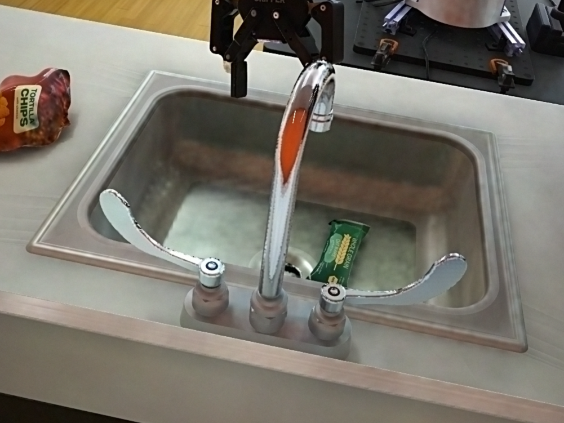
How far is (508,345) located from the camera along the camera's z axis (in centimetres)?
57.2

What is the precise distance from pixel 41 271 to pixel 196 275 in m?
0.143

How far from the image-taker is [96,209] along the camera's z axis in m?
0.672

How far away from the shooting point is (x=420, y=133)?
0.826 m

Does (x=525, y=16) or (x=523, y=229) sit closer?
(x=523, y=229)

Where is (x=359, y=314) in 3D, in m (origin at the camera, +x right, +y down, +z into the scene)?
(0.071, 0.095, 0.581)

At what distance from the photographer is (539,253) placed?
675mm

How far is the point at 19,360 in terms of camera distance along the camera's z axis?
0.457 metres

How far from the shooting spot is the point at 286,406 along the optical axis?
0.436 metres

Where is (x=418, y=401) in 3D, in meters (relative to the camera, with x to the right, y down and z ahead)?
(0.088, 0.122, 0.406)

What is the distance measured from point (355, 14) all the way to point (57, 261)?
2.578ft

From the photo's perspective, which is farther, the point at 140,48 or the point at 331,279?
the point at 140,48

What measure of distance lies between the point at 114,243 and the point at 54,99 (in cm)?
22.1

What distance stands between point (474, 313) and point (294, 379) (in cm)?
25.2

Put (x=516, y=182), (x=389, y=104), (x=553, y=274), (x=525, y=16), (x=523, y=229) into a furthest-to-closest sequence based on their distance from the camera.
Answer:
(x=525, y=16), (x=389, y=104), (x=516, y=182), (x=523, y=229), (x=553, y=274)

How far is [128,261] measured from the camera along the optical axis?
59.9cm

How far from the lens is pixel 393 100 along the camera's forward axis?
2.894 feet
